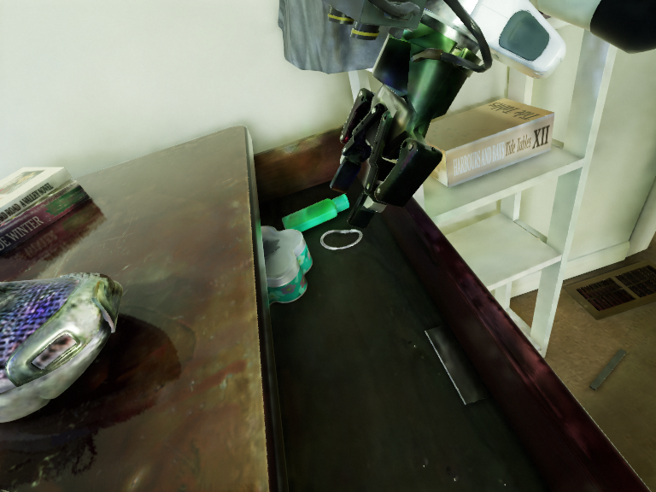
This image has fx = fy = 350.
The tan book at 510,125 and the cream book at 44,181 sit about 685 millimetres from each other.
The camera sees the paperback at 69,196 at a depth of 465 millimetres.
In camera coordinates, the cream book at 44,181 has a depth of 451 millimetres.
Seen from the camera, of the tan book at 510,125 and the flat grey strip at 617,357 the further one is the flat grey strip.
